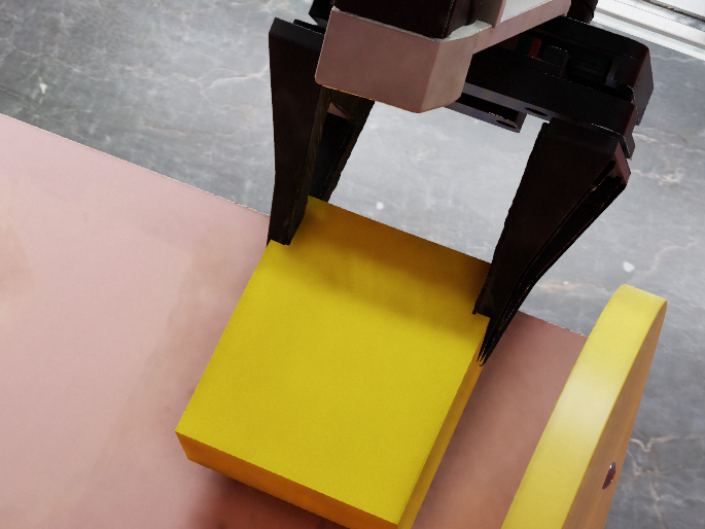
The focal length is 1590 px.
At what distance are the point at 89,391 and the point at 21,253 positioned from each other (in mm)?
55

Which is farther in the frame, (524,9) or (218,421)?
(218,421)

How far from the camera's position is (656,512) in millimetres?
883

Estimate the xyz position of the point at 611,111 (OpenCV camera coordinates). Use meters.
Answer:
(0.071, -0.042, 0.439)

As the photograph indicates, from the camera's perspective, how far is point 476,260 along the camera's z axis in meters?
0.472

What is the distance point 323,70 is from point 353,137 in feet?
0.396

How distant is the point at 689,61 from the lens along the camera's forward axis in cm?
99.0

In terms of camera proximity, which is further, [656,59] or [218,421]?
[656,59]

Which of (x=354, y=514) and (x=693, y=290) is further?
(x=693, y=290)

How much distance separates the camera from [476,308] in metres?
0.463

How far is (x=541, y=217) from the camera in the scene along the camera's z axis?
0.451 metres

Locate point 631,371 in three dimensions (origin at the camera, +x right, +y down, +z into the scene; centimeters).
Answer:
(6.6, 2.5, 37.6)

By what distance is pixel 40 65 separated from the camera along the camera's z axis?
102.3cm

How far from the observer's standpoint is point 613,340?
1.236 ft

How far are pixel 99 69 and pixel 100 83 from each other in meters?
0.011

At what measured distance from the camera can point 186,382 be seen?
499mm

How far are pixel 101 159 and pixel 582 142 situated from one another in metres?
0.173

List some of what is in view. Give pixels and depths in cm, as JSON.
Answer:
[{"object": "yellow cleaning sponge", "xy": [301, 393], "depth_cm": 45.7}]
